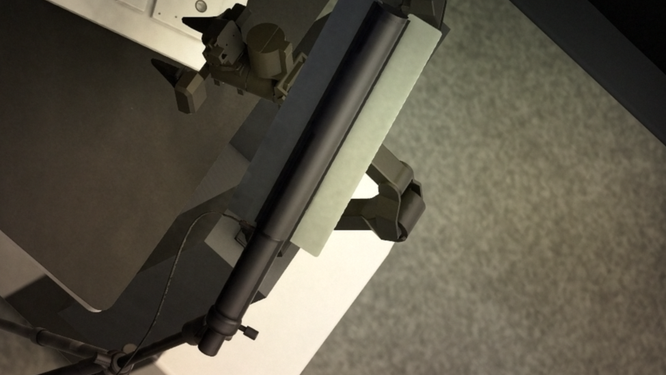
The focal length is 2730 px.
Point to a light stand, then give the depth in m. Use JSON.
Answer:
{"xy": [309, 136], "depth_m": 3.701}

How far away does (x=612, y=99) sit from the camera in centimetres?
603.7

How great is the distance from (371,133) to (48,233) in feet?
2.48

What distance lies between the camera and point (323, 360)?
18.027 ft

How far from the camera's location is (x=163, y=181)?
14.434 feet

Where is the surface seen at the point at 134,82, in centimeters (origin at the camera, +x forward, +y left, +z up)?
(441.7, 32.1, 17.0)

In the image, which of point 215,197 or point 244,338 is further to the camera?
point 244,338

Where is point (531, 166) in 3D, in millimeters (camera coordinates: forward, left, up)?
(5879, -427, 46)

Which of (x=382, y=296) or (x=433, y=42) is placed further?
(x=382, y=296)

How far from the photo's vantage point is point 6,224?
4.24 m

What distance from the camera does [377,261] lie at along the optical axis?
525.8cm

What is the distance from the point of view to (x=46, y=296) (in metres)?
5.01

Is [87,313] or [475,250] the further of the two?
[475,250]

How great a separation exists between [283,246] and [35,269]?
74.5 cm

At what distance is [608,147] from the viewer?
5999 millimetres

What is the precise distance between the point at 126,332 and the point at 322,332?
0.50 metres

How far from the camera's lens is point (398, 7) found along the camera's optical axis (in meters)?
4.68

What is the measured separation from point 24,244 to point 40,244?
0.092 ft
